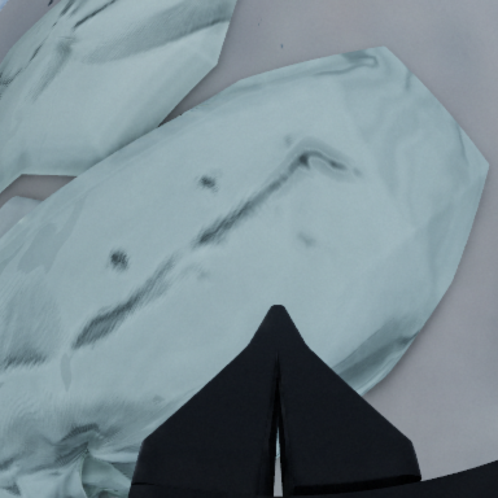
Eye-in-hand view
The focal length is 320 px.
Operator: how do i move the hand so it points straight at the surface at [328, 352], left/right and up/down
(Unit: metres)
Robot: right by 0.034 m / down by 0.084 m
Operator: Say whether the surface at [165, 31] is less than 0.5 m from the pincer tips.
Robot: yep
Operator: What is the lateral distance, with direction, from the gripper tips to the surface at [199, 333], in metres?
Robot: left by 0.052 m
